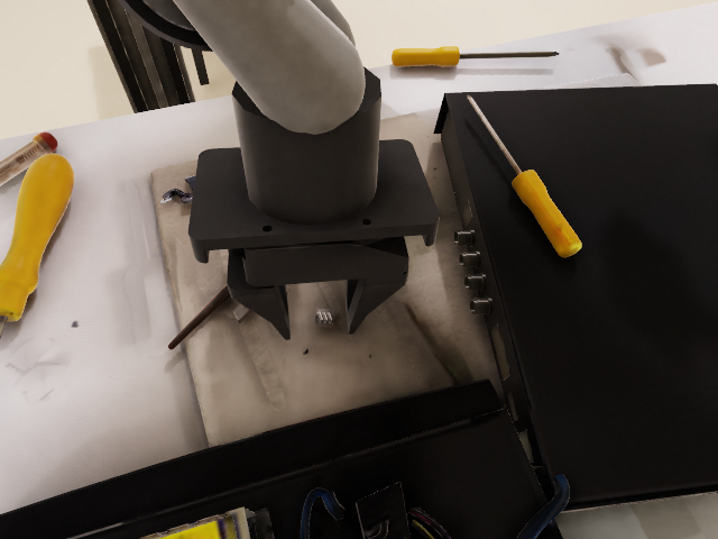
From the viewpoint of this photo, the small yellow screwdriver at <543, 213> is 29.9 centimeters away.
Seen from the camera, the brown paint brush at <198, 320> lies at a depth of 30.8 centimeters.
Between pixel <302, 513> and the large yellow screwdriver at <42, 208>, the one lying at greater depth is the large yellow screwdriver at <42, 208>.
